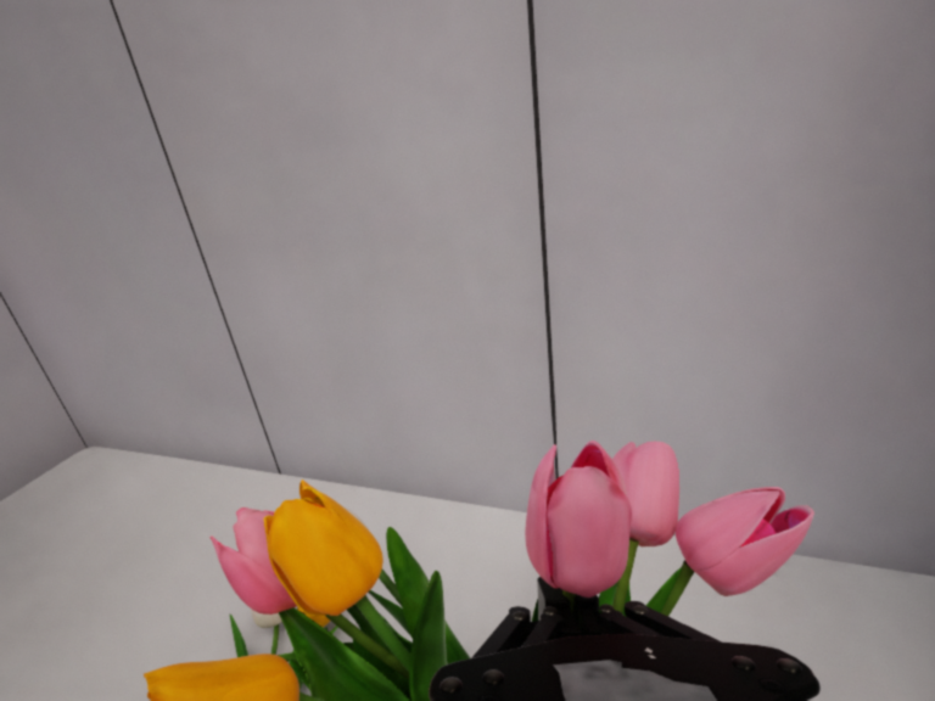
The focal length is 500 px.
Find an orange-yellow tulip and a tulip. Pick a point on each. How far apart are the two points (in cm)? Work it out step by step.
Orange-yellow tulip: at (322, 583), depth ≈ 17.3 cm
Tulip: at (598, 512), depth ≈ 13.9 cm
Difference in the image plane ≈ 9.4 cm
Depth difference = 17.3 - 13.9 = 3.4 cm
Straight-line distance = sqrt(difference in the image plane^2 + depth difference^2) = sqrt(9.4^2 + 3.4^2) = 10.0 cm
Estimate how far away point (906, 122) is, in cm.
34.0
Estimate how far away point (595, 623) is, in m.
0.154
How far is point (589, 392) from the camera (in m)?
0.519
